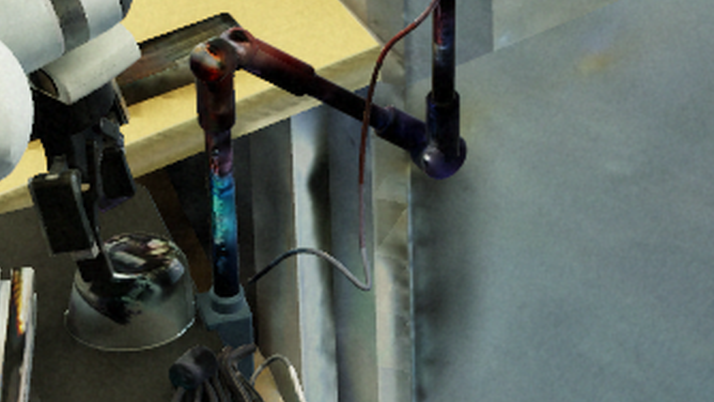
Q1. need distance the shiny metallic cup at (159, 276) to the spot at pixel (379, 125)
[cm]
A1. About 19 cm.

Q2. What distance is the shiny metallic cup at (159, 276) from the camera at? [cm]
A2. About 397 cm.

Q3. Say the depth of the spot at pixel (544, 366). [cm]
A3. About 473 cm.

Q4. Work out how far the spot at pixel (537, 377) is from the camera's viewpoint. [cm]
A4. About 474 cm.

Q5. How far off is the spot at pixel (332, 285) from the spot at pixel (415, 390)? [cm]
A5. About 16 cm.

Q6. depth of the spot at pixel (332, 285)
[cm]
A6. About 455 cm.

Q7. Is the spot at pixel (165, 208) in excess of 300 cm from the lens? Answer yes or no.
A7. Yes.

